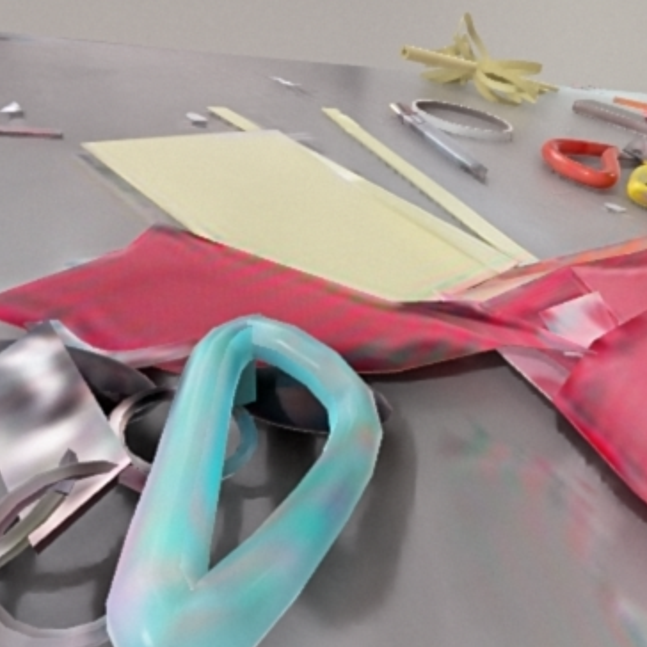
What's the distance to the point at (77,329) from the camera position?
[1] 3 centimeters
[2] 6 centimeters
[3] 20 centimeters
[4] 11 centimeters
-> 4
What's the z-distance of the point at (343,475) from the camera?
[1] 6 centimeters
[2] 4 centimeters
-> 1
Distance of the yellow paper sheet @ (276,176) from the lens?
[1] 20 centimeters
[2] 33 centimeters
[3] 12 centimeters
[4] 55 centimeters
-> 1
